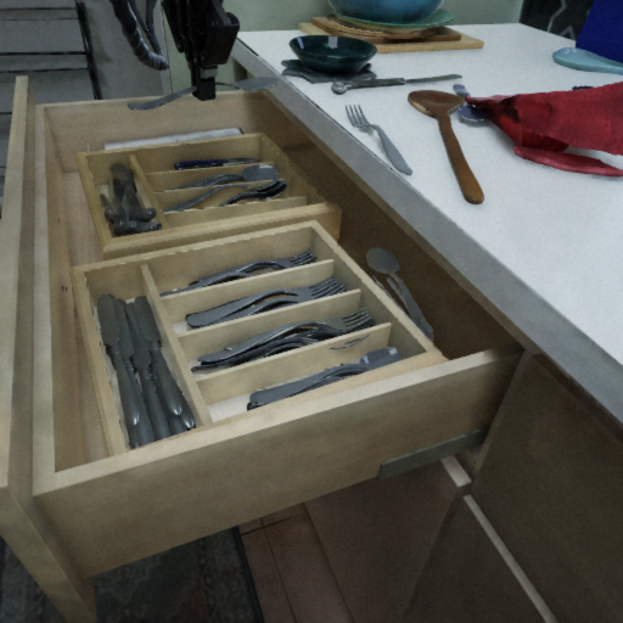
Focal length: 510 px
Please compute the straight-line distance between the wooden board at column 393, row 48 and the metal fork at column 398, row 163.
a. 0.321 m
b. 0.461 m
b. 0.461 m

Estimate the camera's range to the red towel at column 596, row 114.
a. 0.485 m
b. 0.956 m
a. 0.485 m

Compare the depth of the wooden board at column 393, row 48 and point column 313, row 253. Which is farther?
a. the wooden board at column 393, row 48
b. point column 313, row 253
a. the wooden board at column 393, row 48

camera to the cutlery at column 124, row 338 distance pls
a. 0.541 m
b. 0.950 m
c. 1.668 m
a. 0.541 m

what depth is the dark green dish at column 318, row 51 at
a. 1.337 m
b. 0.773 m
b. 0.773 m

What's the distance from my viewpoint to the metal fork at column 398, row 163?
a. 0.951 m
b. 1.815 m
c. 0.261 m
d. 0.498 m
d. 0.498 m

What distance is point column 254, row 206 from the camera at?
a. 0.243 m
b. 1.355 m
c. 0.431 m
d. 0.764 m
d. 0.764 m

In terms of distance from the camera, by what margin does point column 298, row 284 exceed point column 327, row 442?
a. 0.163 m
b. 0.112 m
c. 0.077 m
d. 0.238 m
d. 0.238 m

